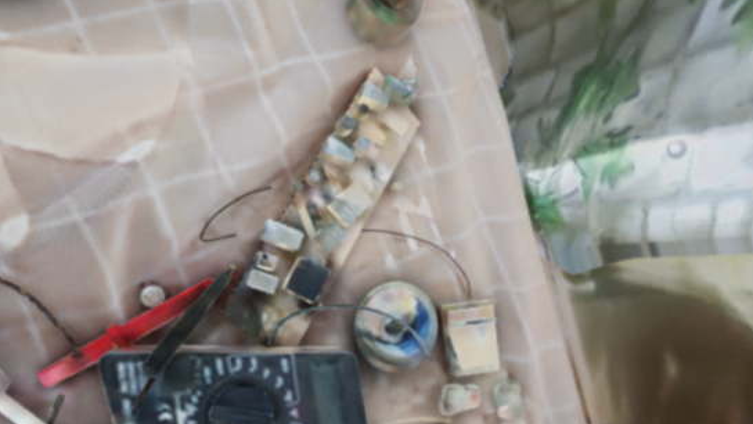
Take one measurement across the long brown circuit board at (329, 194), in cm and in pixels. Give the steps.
Real span ≈ 16.7 cm
Endpoints: (252, 336), (394, 78)
Span in the image = sqrt((394 - 252)^2 + (336 - 78)^2) = 294 px
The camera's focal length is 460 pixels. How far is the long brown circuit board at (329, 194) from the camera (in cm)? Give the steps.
Depth = focal length * real span / span in the image = 460 * 16.7 / 294 = 26.1 cm
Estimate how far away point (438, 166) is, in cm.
29.8
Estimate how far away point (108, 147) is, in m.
0.23
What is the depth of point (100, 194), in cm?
23.2
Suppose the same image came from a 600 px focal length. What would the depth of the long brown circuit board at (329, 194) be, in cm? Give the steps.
Depth = focal length * real span / span in the image = 600 * 16.7 / 294 = 34.1 cm
